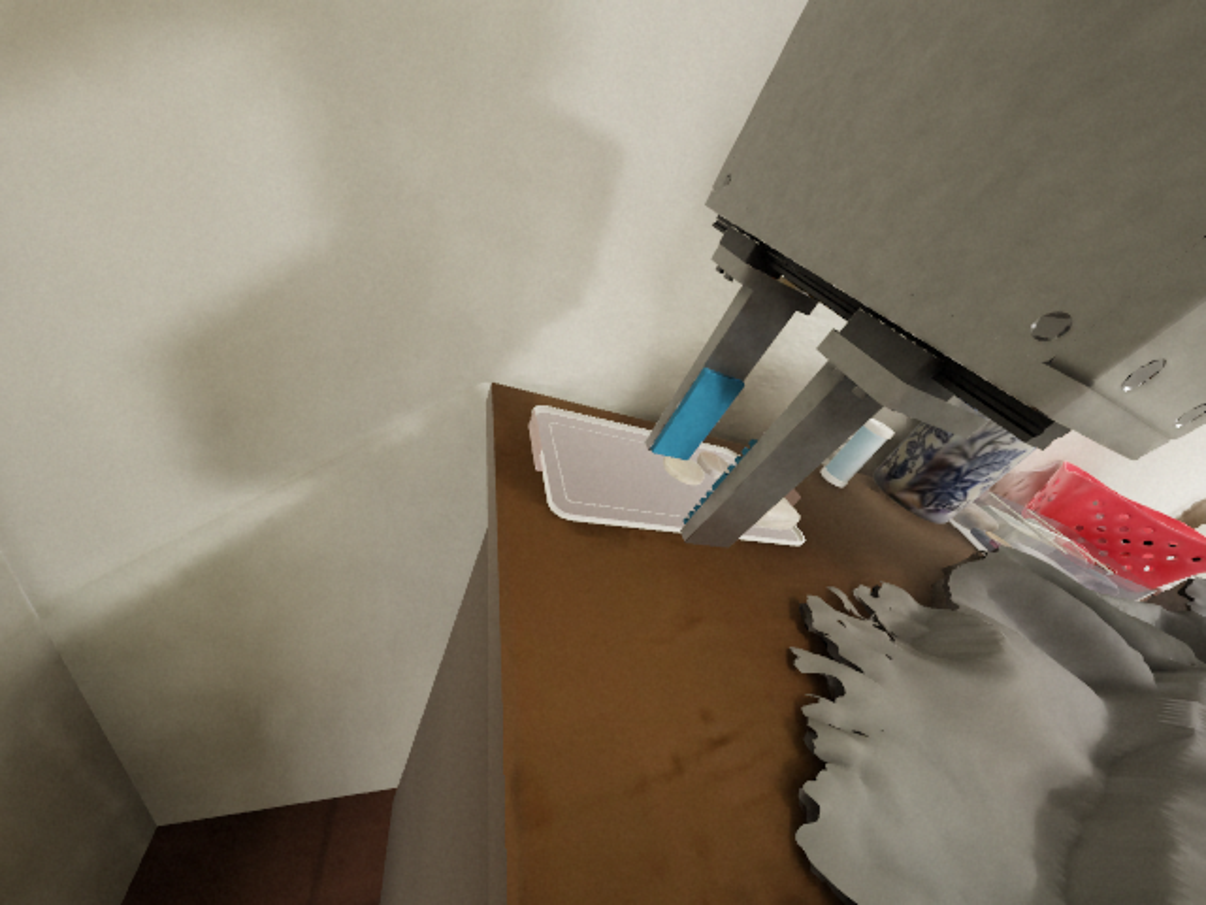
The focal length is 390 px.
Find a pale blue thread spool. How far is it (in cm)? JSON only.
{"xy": [860, 451], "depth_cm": 32.9}
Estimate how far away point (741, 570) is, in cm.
19.8
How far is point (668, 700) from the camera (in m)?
0.128
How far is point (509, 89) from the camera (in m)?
0.175
